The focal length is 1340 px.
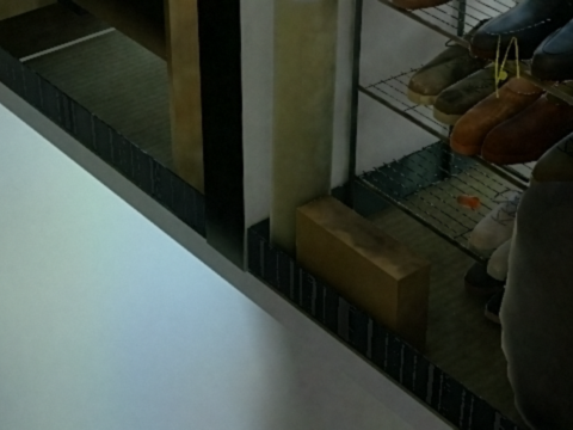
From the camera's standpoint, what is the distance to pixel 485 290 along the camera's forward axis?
101.31 inches

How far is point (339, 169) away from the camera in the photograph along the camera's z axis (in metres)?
2.701

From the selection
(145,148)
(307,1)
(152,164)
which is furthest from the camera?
(145,148)

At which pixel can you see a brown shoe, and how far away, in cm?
(485, 118), 240.0 cm

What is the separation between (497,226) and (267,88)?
501 mm

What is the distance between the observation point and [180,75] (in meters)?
2.645

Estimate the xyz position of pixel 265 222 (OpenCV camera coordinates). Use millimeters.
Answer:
(-41, 15, 2626)

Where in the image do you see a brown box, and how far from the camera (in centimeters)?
(337,235), 238.2 centimeters

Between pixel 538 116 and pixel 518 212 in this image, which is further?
pixel 538 116

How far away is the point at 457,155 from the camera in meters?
2.930

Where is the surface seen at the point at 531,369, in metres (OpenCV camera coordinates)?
(0.393, 0.248, 2.143)

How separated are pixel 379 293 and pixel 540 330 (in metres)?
0.346

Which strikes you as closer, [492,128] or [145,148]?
[492,128]

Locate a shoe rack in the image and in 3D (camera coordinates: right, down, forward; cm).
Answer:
(350, 182), at (13.0, -6.7, 271.8)

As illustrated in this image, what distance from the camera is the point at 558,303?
2.024 metres

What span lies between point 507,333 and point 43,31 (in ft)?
5.846

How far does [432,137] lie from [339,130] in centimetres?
28.9

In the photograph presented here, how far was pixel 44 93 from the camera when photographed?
122.75 inches

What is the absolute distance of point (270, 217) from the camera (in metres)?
2.563

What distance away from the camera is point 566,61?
2.174 metres
